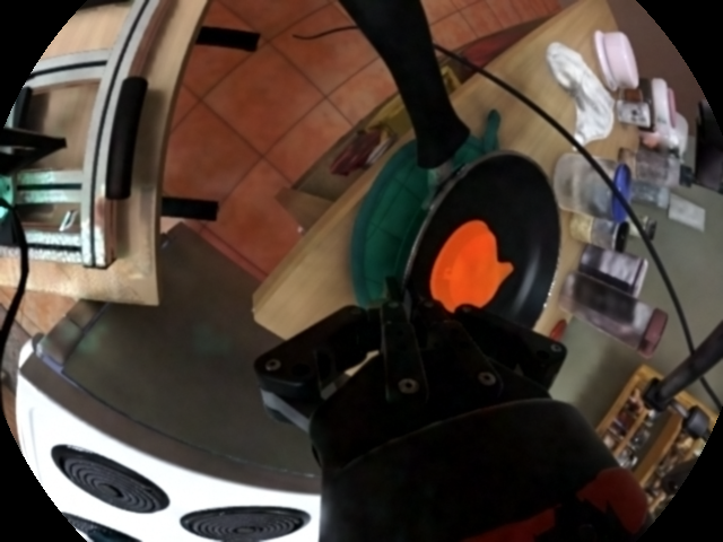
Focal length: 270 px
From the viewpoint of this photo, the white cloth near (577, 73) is 196 millimeters away.
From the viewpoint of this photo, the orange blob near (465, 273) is 198 millimeters away.
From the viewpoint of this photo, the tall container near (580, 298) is 333 millimeters away.
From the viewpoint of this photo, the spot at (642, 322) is 227 millimeters away.
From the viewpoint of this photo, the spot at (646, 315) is 224 millimeters away.
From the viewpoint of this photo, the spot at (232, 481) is 226 millimeters away.
